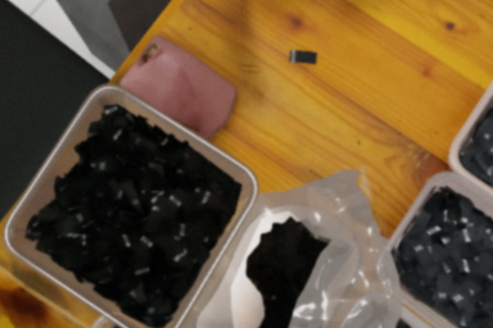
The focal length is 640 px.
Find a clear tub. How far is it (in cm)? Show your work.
Position in the image: (58, 165)
Edges: (77, 298), (188, 128)
Span in pixels = sqrt((188 - 77)^2 + (298 - 128)^2) = 203 px
Physical span ≈ 16.7 cm
Depth = focal length * physical span / span in pixels = 640 * 16.7 / 203 = 52.7 cm
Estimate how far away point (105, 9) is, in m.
0.703
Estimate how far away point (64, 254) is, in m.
0.565
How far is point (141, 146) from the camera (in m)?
0.578
